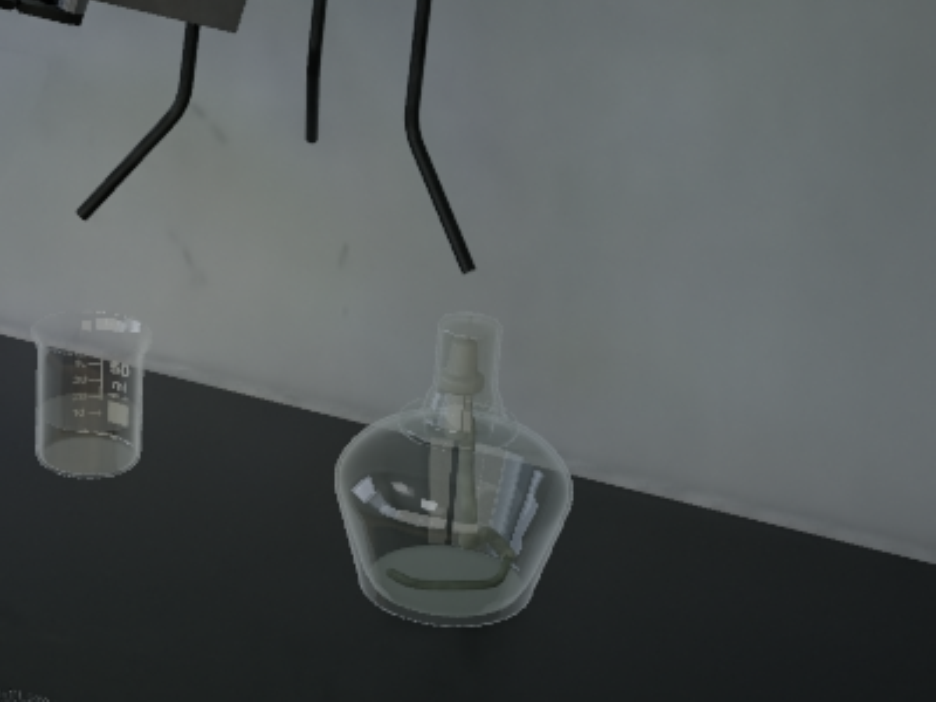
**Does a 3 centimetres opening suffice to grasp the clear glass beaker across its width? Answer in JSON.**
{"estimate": false}

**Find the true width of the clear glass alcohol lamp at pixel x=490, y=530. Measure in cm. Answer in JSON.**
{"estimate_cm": 8.5}

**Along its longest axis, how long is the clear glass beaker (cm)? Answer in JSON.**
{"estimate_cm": 7.6}

